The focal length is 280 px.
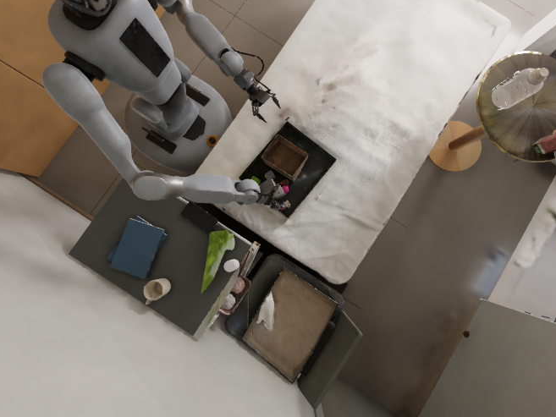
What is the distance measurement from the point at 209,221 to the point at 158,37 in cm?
68.9

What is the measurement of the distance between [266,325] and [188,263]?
0.506 meters

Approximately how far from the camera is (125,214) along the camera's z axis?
1.275 metres

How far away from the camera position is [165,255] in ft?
4.116

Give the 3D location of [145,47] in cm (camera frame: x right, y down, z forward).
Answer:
(-40.2, -48.9, 88.6)

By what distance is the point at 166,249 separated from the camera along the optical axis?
1.257 m

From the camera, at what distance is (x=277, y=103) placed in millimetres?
1355

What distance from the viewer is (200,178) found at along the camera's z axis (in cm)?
105.2

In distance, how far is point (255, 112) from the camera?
1.319 meters

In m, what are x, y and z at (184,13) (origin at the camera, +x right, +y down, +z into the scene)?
(-0.376, -0.789, 1.172)

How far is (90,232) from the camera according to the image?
127.1cm

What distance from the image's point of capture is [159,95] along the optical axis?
42.73 inches

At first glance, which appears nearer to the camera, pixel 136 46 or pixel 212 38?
pixel 136 46

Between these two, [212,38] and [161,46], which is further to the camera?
[212,38]

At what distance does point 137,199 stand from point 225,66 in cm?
68.3

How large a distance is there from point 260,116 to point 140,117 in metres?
0.778

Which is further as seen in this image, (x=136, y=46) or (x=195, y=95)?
(x=195, y=95)
